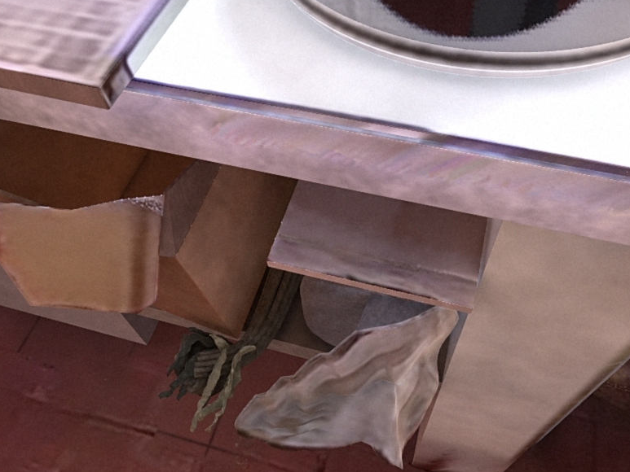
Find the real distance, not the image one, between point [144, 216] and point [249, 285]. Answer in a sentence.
The distance is about 0.211m.

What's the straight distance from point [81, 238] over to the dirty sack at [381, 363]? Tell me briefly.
Around 0.255m, point to point.

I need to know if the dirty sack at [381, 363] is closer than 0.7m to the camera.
Yes

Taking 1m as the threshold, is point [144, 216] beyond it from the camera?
No

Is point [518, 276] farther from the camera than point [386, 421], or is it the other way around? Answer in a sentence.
The farther one is point [386, 421].

